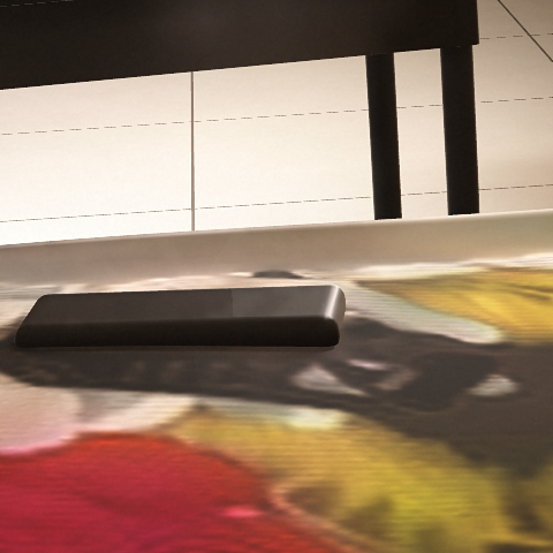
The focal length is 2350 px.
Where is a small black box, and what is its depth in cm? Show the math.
Pixel: (320, 315)
Opposite edges: (25, 316), (344, 315)
Size in pixels = sqrt((344 - 25)^2 + (316 - 315)^2) = 319 px
True size: about 10.9 cm
Distance = focal length * true size / size in pixels = 2350 * 10.9 / 319 = 80.3 cm
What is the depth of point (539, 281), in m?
0.84
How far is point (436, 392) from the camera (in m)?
0.73
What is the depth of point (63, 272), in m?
0.89
